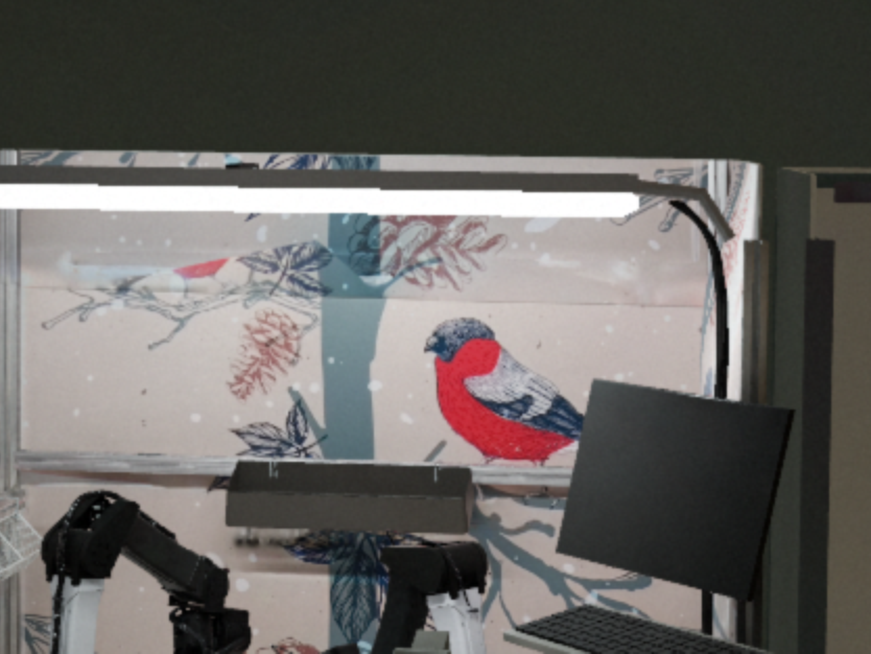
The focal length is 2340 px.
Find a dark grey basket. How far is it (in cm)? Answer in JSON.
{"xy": [297, 492], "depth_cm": 396.3}
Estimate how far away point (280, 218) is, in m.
3.989
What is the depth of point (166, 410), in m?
4.022
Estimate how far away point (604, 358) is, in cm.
395.4
